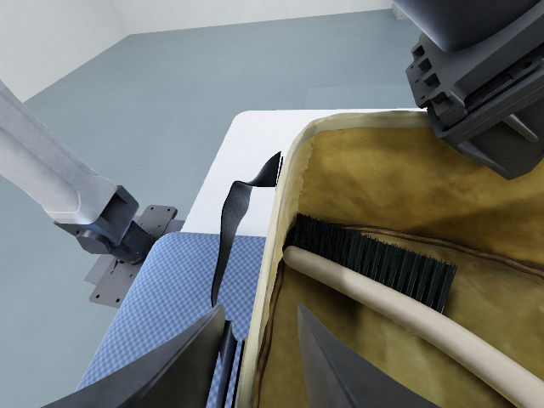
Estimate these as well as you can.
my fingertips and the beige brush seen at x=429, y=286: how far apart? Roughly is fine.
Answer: 14 cm.
